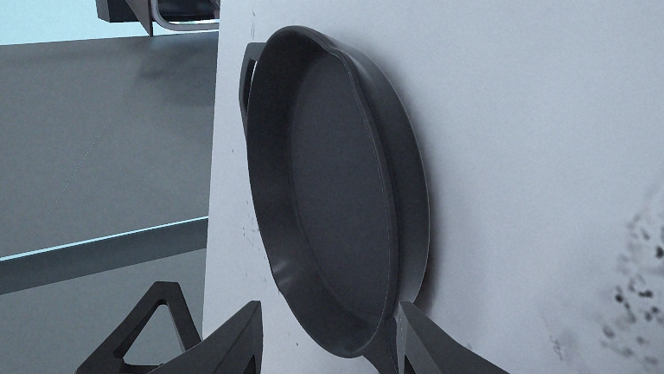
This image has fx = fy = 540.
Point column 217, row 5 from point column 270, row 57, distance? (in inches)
66.5

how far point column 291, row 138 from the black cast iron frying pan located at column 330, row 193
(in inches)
2.9

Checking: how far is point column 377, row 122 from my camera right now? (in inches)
10.9

